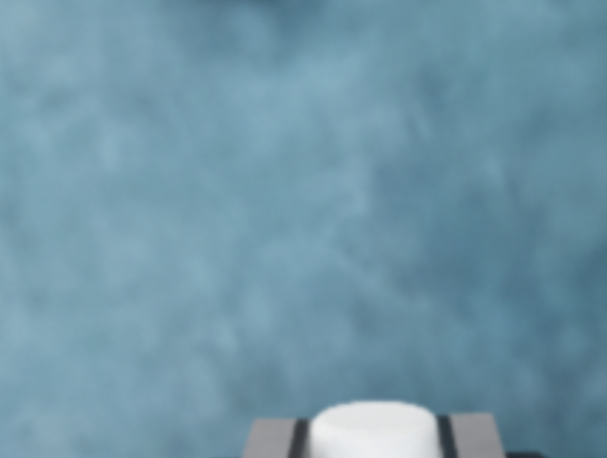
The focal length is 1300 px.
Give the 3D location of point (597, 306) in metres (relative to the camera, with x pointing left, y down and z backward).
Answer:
(-0.049, 0.013, -0.213)

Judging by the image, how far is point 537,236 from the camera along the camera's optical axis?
21.2cm

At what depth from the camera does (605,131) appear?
0.210 m

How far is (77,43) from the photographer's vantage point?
0.214m

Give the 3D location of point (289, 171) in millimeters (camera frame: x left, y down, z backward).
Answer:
(2, -9, -214)

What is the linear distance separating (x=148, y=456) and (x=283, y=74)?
6.8 centimetres

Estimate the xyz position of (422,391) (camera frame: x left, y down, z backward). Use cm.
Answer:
(-2.0, 2.7, -21.6)

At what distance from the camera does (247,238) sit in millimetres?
215

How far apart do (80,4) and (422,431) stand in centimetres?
10.2

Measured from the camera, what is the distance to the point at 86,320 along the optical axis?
0.219 meters

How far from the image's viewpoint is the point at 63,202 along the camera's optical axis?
0.217 metres

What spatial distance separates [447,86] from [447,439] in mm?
83

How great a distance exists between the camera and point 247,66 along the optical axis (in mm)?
212

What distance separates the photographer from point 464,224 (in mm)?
213

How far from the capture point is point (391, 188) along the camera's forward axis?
213 mm
